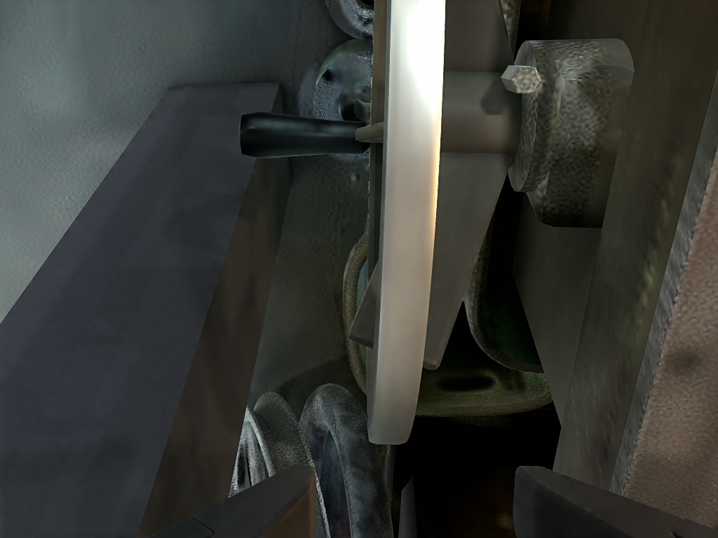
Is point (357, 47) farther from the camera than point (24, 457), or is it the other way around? It's point (357, 47).
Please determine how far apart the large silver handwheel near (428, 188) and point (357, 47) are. My estimate is 0.745 m.
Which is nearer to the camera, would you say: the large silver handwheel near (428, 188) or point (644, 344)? Should be the large silver handwheel near (428, 188).
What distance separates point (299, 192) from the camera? Estimated at 1.053 m.
